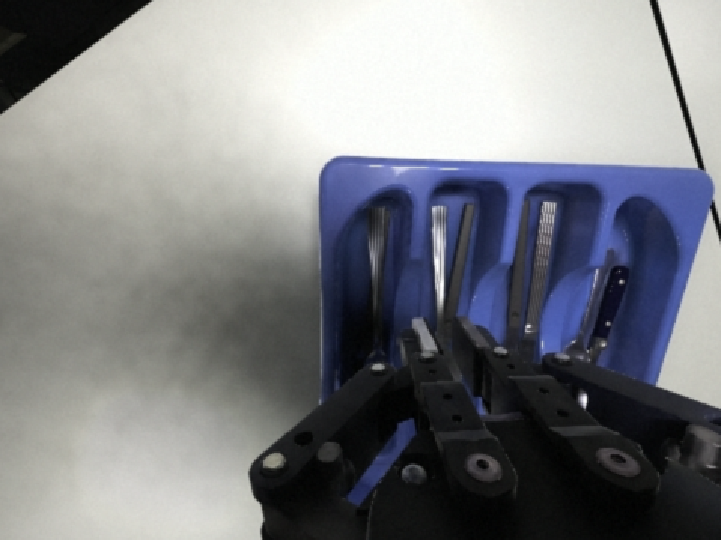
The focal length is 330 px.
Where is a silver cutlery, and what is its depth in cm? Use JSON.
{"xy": [378, 253], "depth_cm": 28.0}
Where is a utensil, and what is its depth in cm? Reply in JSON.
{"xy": [465, 233], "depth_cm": 27.7}
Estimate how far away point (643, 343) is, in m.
0.28
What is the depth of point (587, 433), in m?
0.07
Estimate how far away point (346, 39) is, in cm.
25.3
